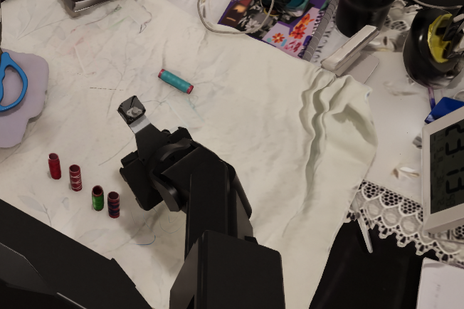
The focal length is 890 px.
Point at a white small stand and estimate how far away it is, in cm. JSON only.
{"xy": [349, 51], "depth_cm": 131.2}
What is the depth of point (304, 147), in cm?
129.0
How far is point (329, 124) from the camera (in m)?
1.28
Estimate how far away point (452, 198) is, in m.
1.19
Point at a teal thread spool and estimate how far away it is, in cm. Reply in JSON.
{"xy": [167, 77], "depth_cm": 136.2}
